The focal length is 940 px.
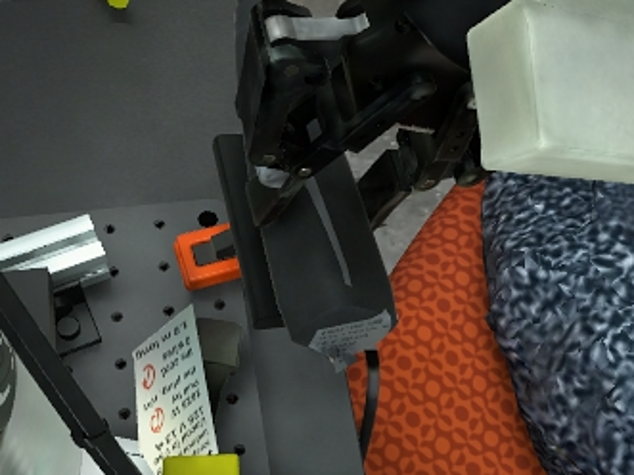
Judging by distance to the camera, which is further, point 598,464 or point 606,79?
point 598,464

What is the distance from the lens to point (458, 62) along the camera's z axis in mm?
293

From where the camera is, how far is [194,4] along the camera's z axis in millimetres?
591

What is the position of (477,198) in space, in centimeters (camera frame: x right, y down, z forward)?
(14.2, -3.5, 82.3)

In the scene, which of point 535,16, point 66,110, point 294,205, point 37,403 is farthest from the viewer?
point 66,110

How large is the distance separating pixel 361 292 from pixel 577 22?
170 mm

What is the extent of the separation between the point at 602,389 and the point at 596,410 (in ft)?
0.051

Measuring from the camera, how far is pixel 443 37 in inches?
11.38

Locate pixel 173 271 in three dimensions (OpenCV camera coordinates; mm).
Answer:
(-73, 17, 485)

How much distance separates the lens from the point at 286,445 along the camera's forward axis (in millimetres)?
455

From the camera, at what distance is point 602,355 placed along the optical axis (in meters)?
0.663

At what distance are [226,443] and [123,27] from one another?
271mm

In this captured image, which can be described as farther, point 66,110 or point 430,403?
point 430,403

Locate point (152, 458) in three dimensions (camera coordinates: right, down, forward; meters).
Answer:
(-0.068, 0.091, 0.389)

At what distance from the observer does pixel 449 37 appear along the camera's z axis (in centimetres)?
28.8

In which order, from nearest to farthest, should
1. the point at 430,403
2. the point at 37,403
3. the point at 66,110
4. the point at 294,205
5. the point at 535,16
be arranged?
the point at 535,16 → the point at 37,403 → the point at 294,205 → the point at 66,110 → the point at 430,403

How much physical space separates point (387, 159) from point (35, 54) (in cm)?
26.4

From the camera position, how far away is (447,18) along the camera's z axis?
0.935 ft

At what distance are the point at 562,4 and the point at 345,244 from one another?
0.561ft

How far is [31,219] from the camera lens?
0.494 m

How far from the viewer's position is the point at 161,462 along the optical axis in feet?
1.300

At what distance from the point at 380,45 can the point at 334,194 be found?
9.7 centimetres

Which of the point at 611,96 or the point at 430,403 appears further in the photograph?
the point at 430,403
